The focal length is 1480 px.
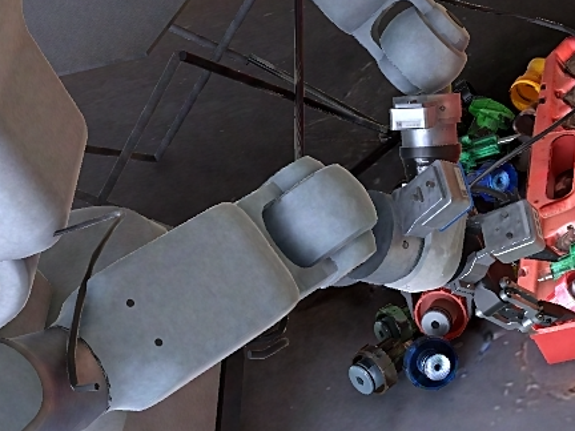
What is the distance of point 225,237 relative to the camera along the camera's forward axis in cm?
109.2

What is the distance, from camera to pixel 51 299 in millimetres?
1603

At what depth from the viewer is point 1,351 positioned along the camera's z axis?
0.95m

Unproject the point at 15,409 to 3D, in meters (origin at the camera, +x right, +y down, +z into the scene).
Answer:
(-0.166, 0.119, 0.929)

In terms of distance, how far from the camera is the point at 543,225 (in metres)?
1.69

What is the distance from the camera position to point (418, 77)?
1607 mm

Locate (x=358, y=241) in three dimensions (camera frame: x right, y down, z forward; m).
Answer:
(0.056, 0.020, 1.156)

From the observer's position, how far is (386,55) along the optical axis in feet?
5.31

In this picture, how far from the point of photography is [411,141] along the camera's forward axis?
1.63 metres

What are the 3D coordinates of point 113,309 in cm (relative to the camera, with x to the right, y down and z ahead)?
(-11.8, 6.4, 102.7)

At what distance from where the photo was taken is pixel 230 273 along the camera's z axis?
1081 millimetres

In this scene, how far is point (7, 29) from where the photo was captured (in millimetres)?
1344
